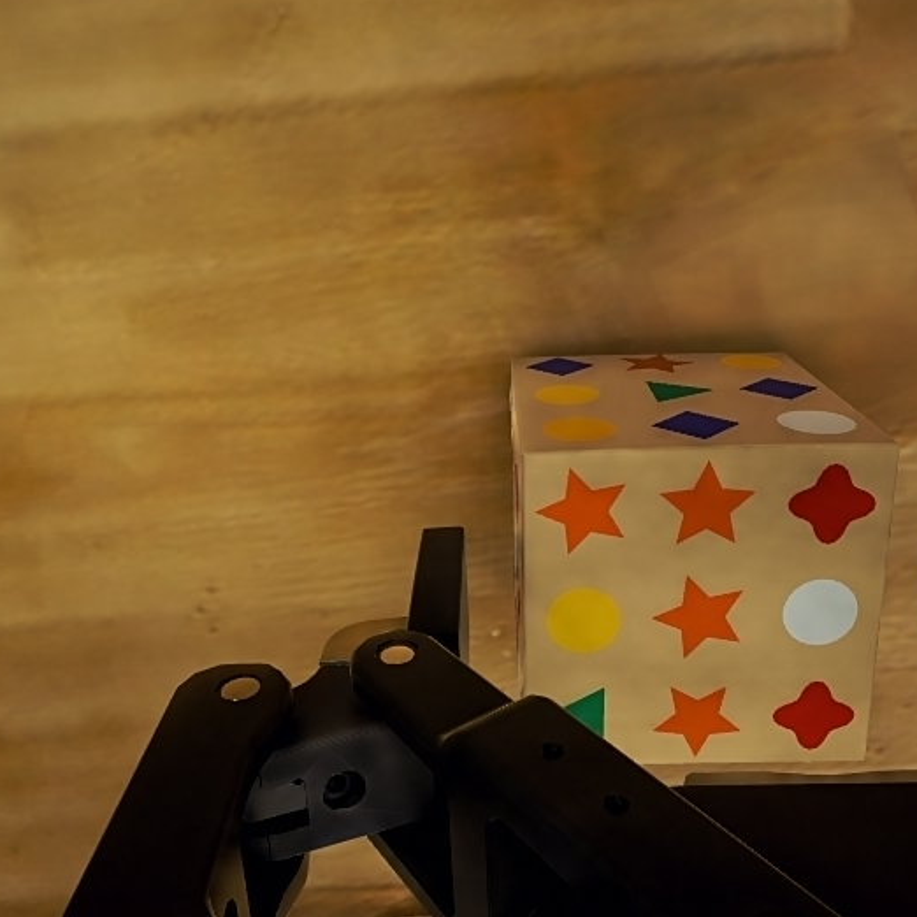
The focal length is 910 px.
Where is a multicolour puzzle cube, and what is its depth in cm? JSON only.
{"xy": [763, 596], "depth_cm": 14.3}
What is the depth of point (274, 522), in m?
0.205
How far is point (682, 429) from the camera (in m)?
0.143
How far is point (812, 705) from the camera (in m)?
0.148
